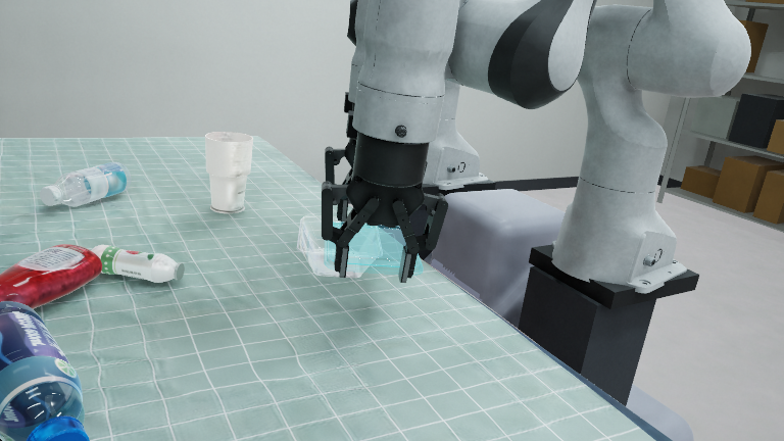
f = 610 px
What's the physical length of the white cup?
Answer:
It's about 14.4 centimeters long.
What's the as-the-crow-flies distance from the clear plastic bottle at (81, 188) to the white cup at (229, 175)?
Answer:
Roughly 23.2 centimeters.
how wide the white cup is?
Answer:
My estimate is 7.0 centimeters.
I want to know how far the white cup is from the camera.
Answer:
It's roughly 102.7 centimeters from the lens.
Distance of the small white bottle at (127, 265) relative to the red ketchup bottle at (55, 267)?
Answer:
8.7 centimeters
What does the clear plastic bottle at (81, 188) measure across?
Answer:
I'd estimate 5.3 centimeters.
